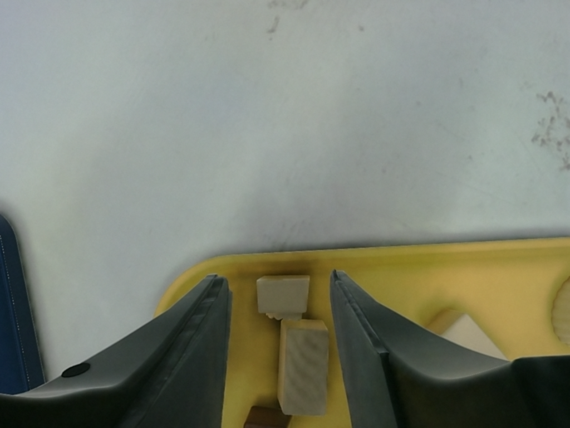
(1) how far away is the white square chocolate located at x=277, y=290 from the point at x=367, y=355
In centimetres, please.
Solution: I'd say 7.2 centimetres.
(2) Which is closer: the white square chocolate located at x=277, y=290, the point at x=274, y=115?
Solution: Pretty sure it's the white square chocolate located at x=277, y=290.
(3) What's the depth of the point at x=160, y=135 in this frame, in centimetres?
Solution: Its depth is about 18.9 centimetres.
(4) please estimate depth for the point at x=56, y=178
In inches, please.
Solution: That's 7.4 inches.
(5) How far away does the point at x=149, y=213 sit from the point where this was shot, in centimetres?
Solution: Approximately 18.5 centimetres.
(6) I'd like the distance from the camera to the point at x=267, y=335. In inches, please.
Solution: 6.9 inches, roughly.
